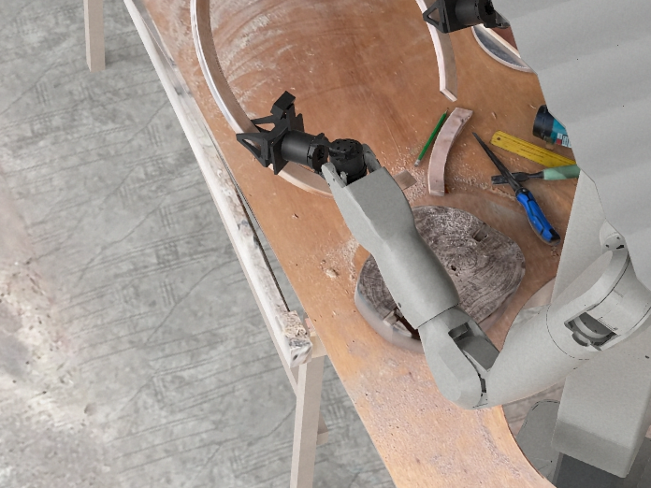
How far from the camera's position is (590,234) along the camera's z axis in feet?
13.072

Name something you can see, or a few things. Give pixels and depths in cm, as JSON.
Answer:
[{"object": "green handled chisel", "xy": [555, 175], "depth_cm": 468.0}, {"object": "curved light wood segment", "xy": [456, 119], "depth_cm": 475.6}, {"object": "blue handled hand saw", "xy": [540, 225], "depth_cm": 460.5}, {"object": "grey round disc", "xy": [508, 55], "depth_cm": 486.2}]

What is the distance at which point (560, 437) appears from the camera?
4517 mm

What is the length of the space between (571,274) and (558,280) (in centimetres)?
3.9

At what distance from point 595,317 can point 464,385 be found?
36.7 centimetres

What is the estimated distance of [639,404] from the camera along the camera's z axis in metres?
4.302

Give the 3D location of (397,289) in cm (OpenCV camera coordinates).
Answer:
(12.5, 7.9, 416.9)

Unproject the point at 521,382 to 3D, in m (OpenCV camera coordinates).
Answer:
(0.329, 0.233, 4.027)

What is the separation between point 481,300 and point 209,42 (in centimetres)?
69.9

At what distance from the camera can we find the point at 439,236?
14.892 feet

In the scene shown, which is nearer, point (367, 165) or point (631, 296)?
point (631, 296)

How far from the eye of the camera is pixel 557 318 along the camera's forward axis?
153.55 inches

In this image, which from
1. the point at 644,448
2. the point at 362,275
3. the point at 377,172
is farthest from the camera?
the point at 644,448

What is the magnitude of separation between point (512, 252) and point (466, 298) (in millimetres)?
142

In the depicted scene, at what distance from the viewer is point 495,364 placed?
407.1cm

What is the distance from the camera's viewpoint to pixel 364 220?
416.3 centimetres

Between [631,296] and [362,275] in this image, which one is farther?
[362,275]

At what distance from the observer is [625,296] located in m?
3.794
